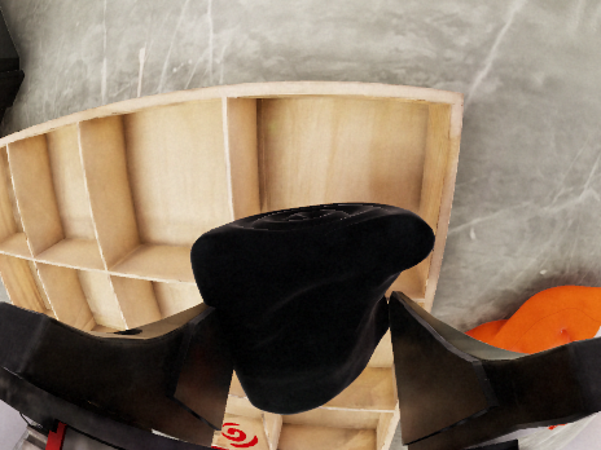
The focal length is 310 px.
Operator: Has point (350, 362) got more than 200 mm of space between it and the camera? Reply YES or NO.
Robot: NO.
Operator: is point (398, 267) behind point (311, 4) depth-wise
Reply YES or NO.
Robot: NO.
Operator: Nearer to camera: the black folded cloth near (306, 261), or point (60, 66)?
Robot: The black folded cloth near (306, 261).
Operator: How far away from the viewer does point (311, 150) sit? [mm]
Robot: Approx. 190 mm.
